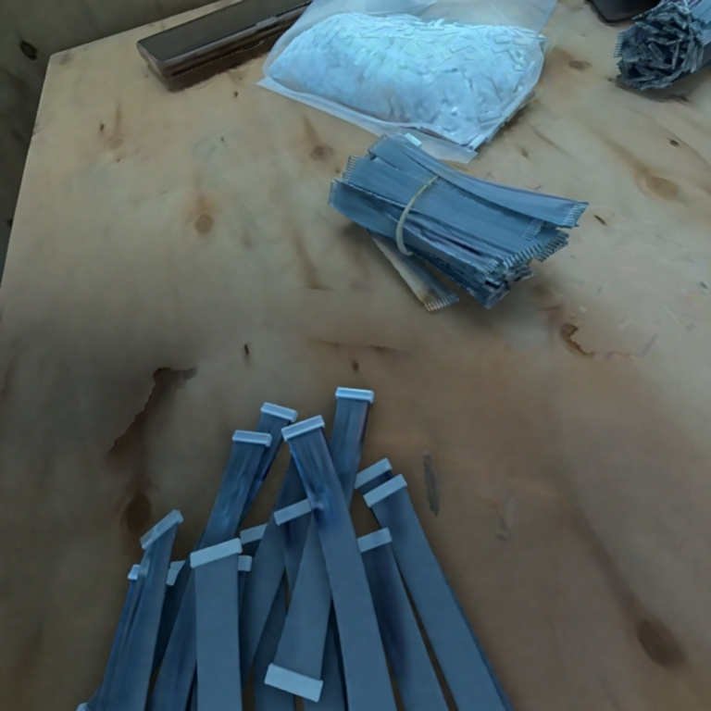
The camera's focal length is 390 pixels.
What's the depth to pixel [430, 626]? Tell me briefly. Approximately 10.2 centimeters.
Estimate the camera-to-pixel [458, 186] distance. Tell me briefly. Estimated at 14.6 centimeters.
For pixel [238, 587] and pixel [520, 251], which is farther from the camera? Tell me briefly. Pixel [520, 251] is the farther one.
